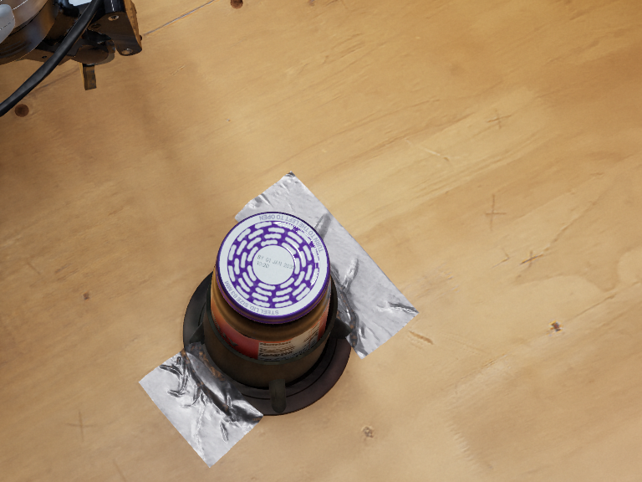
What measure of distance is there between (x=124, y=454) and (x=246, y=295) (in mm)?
166

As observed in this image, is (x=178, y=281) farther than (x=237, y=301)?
Yes

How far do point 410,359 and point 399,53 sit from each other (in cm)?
20.9

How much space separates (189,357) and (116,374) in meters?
0.047

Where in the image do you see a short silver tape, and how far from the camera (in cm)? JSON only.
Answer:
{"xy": [209, 423], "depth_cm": 155.9}

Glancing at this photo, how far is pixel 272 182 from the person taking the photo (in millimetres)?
1613

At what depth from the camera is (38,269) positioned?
1587 millimetres

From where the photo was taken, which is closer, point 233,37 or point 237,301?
point 237,301

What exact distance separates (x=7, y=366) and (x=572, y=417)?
0.354 metres

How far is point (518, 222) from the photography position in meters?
1.611

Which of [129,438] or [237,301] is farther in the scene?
[129,438]

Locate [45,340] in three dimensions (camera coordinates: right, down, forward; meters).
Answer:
(-0.173, 0.062, 1.572)

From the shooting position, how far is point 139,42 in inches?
51.08

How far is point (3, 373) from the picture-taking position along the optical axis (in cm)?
156.4

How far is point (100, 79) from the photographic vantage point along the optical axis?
64.23 inches

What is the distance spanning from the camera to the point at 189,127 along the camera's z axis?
162.3 cm

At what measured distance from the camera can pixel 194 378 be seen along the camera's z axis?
1.567 meters

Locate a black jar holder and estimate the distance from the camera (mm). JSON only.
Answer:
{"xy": [304, 375], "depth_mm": 1572}

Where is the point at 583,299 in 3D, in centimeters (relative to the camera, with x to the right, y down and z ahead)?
(16.7, 3.7, 159.6)
